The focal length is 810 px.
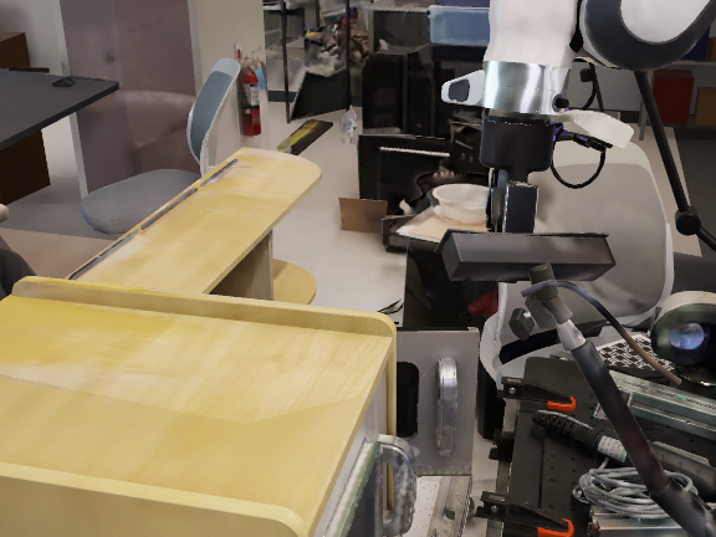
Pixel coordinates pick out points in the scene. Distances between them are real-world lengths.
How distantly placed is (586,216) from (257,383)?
1301 mm

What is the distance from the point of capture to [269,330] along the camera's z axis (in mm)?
738

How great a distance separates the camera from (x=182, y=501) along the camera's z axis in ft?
1.62

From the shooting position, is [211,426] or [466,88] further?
[466,88]

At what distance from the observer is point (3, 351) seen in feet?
2.32

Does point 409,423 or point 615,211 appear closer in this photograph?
point 409,423

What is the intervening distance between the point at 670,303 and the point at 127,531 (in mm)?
838

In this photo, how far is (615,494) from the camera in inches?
33.79

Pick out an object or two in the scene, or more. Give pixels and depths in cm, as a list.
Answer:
- bowl (454, 203): 249.1 cm
- coiled gray cable (629, 477): 95.7 cm

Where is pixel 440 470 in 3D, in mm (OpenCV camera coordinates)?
(89, 217, 866)

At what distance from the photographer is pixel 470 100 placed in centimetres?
81.9

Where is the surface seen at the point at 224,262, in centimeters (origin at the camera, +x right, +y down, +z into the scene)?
(-15.3, -0.6, 93.0)

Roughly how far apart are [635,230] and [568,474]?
3.187 ft

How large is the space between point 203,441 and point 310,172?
0.73 meters

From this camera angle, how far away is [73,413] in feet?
2.02

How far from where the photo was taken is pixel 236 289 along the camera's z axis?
3.671 feet

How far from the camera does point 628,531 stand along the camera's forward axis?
2.766 feet

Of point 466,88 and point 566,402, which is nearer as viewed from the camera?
point 466,88
